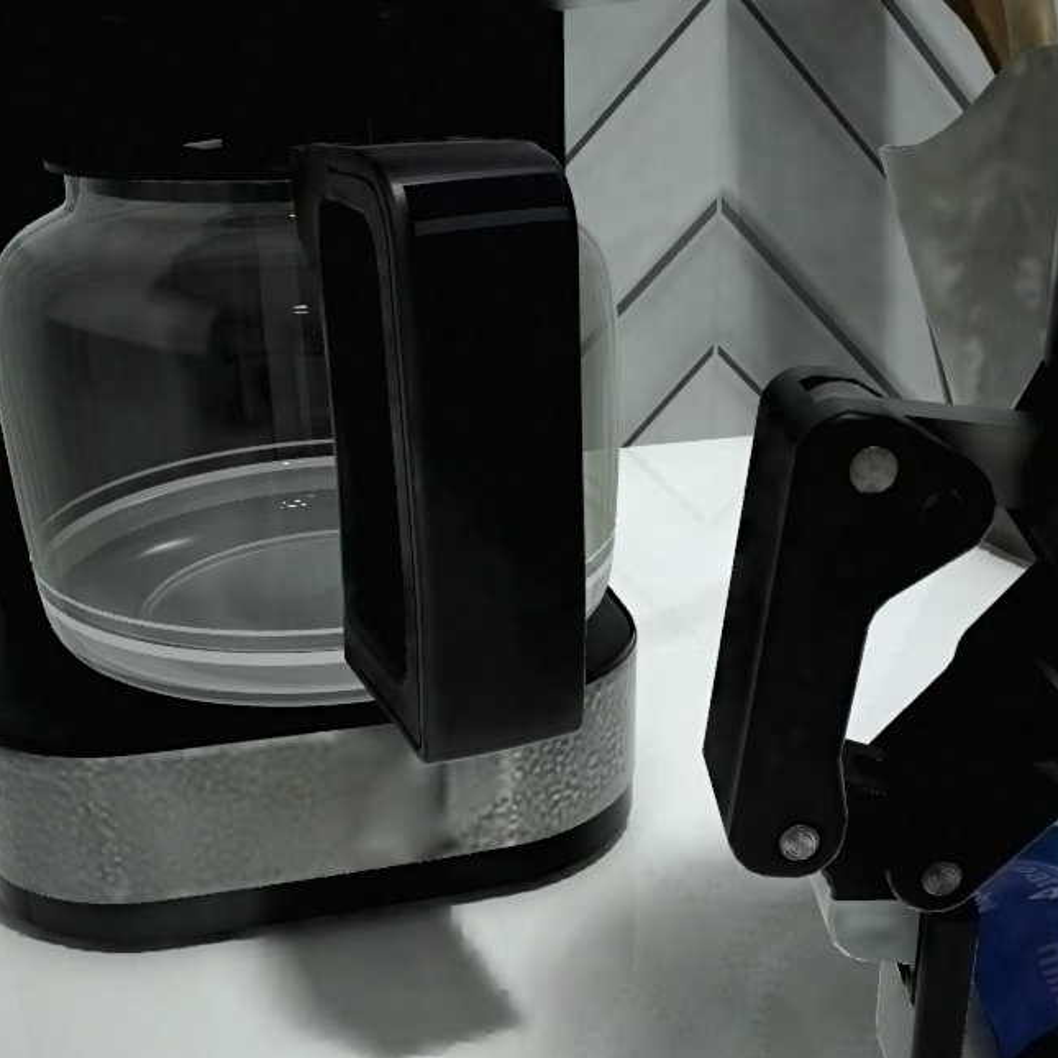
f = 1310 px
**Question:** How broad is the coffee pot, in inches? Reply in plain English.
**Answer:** roughly 4 inches

